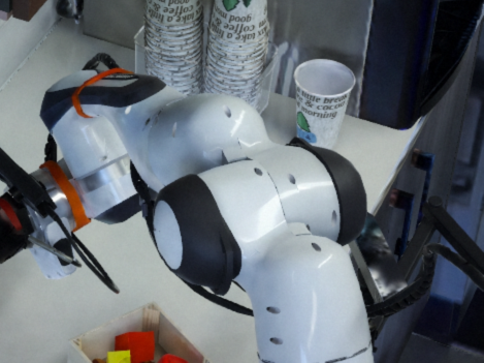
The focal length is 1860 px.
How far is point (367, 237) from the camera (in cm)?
215.2
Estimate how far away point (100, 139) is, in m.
2.170
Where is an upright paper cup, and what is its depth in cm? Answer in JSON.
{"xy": [324, 110], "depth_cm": 266.7}
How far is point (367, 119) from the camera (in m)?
2.786
